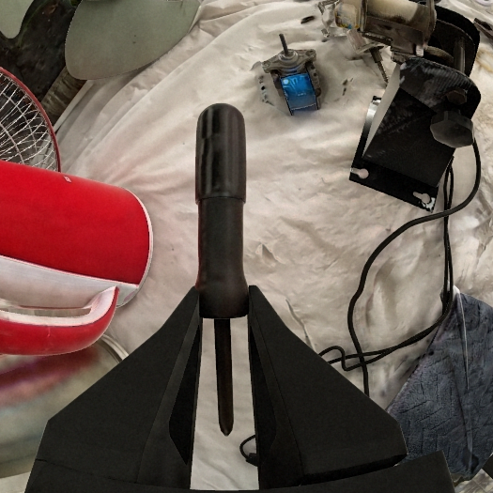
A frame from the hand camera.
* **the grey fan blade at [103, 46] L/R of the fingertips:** Left
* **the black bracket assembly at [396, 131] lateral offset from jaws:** Right: 0.138 m
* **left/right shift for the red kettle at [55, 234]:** Left: 0.147 m
